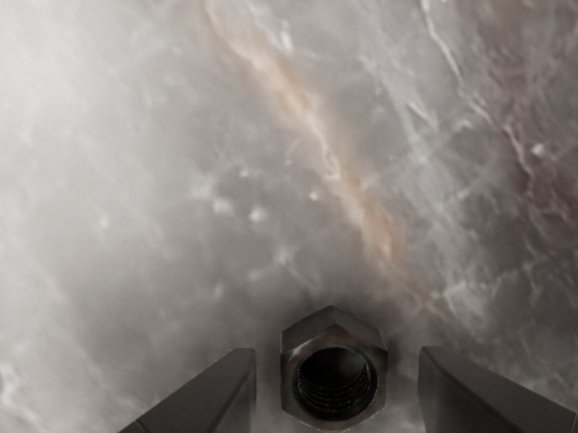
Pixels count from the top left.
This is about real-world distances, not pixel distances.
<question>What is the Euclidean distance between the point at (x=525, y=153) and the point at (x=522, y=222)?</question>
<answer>About 1.4 centimetres</answer>
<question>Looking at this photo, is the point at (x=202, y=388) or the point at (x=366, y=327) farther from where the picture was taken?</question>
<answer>The point at (x=366, y=327)</answer>
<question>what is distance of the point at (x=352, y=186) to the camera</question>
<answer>About 11.0 centimetres</answer>
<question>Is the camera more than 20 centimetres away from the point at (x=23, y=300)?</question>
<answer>No</answer>
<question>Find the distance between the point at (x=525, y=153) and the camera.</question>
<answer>About 10.8 centimetres</answer>
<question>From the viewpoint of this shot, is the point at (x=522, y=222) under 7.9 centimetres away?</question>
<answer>No</answer>
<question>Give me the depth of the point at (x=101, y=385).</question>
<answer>About 12.0 centimetres</answer>
